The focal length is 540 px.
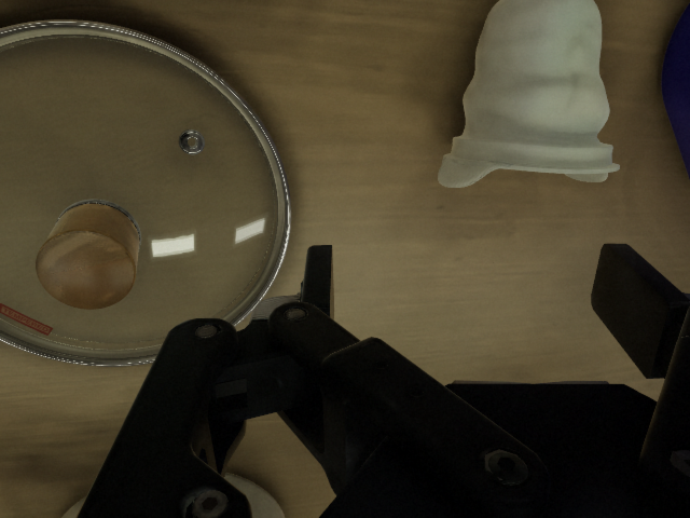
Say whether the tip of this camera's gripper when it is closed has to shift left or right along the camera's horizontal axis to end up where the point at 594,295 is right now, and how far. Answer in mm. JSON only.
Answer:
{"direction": "right", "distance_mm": 40}

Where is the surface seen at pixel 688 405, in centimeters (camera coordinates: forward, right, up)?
(8.3, 5.3, -2.3)

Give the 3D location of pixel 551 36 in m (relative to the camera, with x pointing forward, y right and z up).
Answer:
(0.209, 0.081, 0.087)

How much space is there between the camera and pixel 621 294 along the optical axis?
146 millimetres

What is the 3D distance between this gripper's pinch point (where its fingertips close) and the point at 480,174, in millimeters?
62

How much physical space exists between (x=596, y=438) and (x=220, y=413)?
0.238ft

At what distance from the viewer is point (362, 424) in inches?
3.94

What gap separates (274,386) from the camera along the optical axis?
11.6cm

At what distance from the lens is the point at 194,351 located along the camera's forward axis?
104mm

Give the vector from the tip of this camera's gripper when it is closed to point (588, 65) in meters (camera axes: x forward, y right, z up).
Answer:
(0.044, 0.062, 0.078)

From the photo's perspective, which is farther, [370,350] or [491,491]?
[370,350]

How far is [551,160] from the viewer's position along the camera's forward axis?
214 millimetres

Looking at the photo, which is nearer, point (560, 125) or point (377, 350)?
point (377, 350)

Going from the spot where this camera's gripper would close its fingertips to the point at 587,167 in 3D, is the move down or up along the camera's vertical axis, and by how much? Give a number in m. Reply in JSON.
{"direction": "up", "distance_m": 0.036}

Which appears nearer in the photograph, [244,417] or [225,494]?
[225,494]

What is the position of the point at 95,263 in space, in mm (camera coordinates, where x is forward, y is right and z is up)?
(205, -95, -2)

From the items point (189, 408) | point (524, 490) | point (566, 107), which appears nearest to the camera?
point (524, 490)

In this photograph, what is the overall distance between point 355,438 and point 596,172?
0.546 ft

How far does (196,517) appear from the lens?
7.0 centimetres

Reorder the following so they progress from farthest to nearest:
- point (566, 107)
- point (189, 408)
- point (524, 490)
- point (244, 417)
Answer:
point (566, 107) > point (244, 417) > point (189, 408) > point (524, 490)

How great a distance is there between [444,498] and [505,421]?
0.065 feet

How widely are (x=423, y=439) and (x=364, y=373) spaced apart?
0.017m

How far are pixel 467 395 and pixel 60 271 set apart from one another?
0.170 metres

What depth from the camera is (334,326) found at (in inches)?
4.40

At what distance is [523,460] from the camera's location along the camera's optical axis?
0.241 ft

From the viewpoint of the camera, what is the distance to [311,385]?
0.392ft

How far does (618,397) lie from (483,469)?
37 mm
